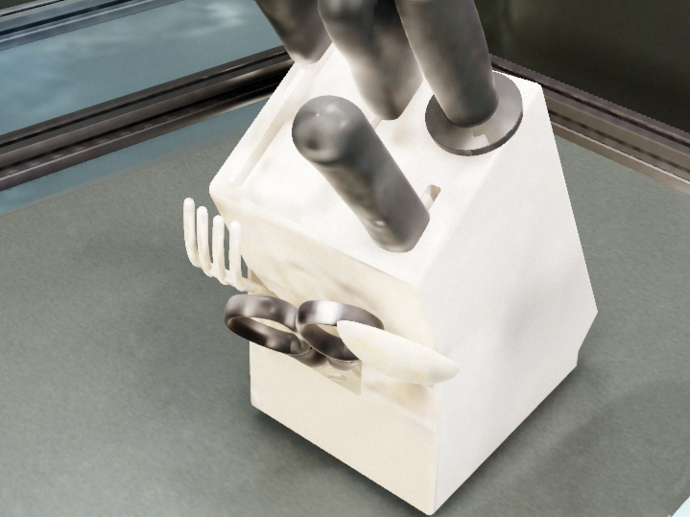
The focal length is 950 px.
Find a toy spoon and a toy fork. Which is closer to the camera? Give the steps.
Toy spoon: at (371, 347), depth ≈ 22.1 cm
Toy fork: at (238, 284), depth ≈ 26.7 cm
Depths: 22.1 < 26.7
Answer: toy spoon
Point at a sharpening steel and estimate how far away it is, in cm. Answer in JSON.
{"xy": [440, 35], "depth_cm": 20.0}
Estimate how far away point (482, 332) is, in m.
0.264
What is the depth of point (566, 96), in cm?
49.8
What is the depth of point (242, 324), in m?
0.269
